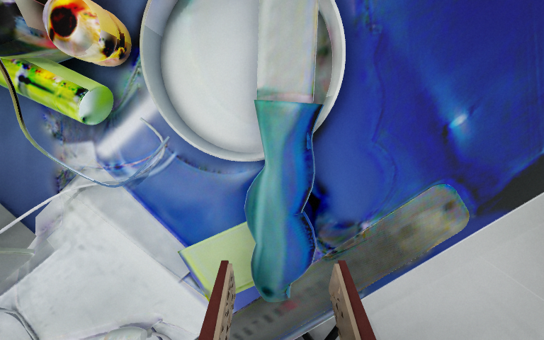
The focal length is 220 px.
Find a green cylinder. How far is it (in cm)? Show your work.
Position in the image: (78, 88)
Endpoints: (46, 106), (64, 66)
Size in the image = sqrt((64 - 46)^2 + (106 - 66)^2) = 44 px
Actual size ≈ 2.3 cm
Distance from the camera = focal length * actual size / size in the image = 220 * 2.3 / 44 = 11.5 cm
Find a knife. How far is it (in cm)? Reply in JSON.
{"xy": [297, 23], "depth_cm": 9.7}
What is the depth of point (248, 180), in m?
0.14
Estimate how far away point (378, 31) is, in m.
0.12
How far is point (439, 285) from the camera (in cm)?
105.5
